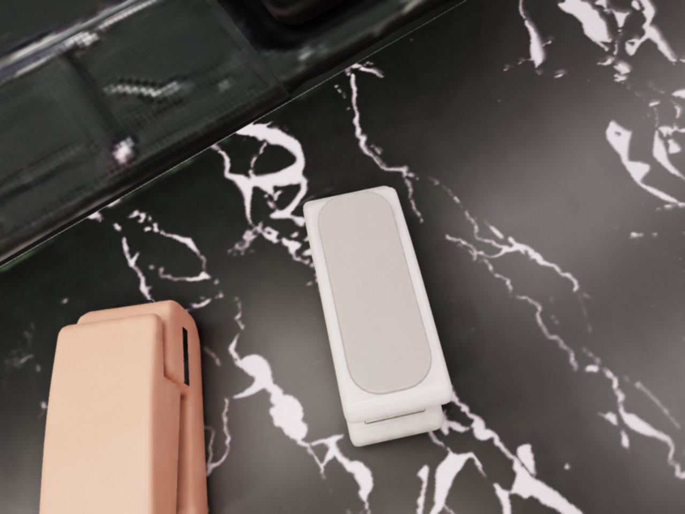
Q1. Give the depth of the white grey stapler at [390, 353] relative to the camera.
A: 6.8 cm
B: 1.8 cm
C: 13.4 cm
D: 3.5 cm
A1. C

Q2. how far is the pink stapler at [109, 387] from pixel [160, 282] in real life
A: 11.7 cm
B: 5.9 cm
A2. B

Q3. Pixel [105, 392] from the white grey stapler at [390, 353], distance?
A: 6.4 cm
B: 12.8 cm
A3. A

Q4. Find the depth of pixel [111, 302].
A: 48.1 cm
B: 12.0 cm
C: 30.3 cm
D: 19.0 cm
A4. D

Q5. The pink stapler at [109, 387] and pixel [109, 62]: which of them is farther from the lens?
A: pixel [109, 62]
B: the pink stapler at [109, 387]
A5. A

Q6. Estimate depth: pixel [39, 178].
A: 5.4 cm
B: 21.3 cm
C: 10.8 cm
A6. B

